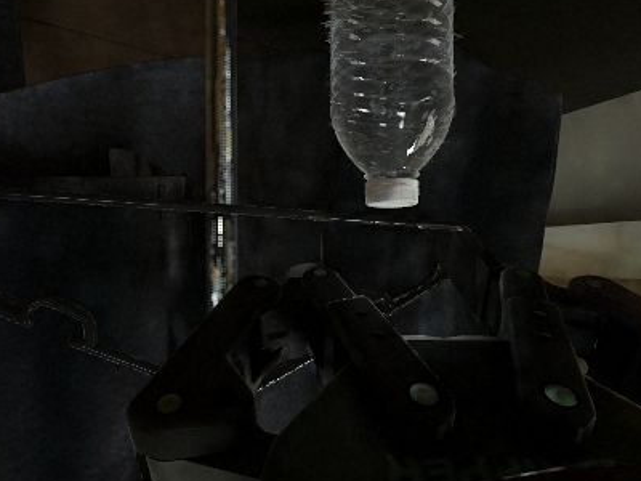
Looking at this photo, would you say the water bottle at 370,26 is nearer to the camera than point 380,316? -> No.
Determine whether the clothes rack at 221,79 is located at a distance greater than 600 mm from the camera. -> No.
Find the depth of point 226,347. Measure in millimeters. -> 90 mm.
